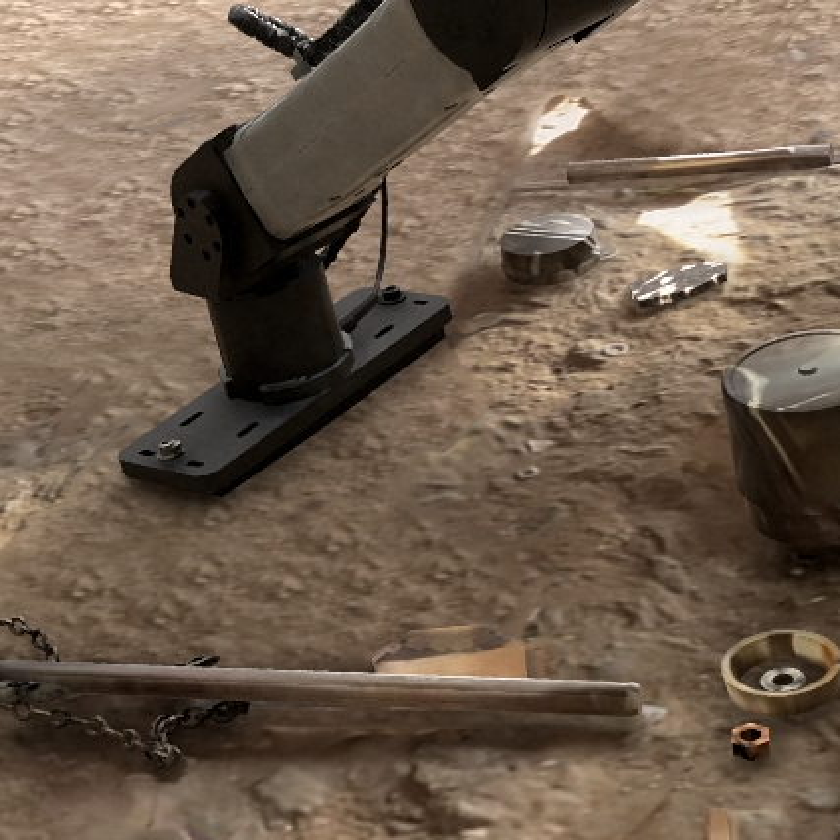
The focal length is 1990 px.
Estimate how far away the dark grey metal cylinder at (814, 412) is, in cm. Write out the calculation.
Actual span ≈ 9.5 cm
Edges: (803, 331), (835, 554)
Apparent span = √((835 − 803)² + (554 − 331)²) = 225 px
Depth = focal length × actual span ÷ apparent span = 1990 × 9.5 ÷ 225 = 84.0 cm
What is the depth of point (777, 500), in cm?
80.7
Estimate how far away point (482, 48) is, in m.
0.738
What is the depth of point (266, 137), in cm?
90.5
